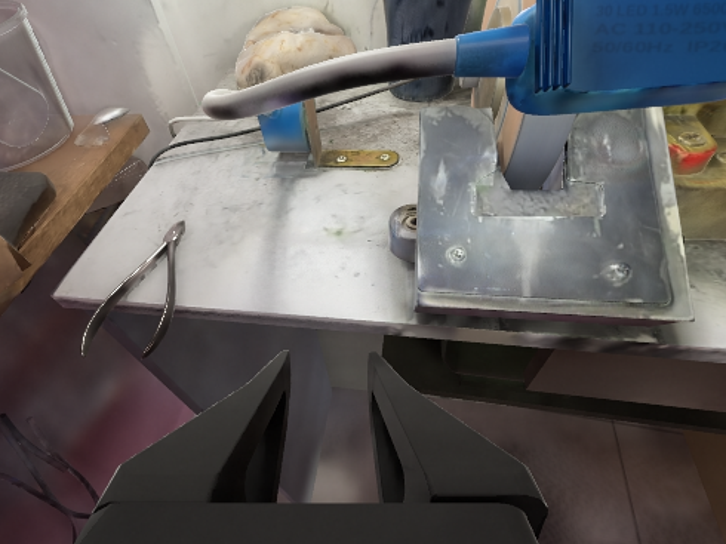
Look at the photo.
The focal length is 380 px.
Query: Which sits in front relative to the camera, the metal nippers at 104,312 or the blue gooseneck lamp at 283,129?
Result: the metal nippers
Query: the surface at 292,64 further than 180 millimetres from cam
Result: yep
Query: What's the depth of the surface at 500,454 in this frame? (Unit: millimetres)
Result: approx. 72 millimetres
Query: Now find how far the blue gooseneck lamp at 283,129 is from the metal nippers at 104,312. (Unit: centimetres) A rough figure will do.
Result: approx. 17 centimetres
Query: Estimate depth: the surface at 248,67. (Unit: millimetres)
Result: approx. 323 millimetres
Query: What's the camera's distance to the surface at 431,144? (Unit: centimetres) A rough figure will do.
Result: approx. 19 centimetres
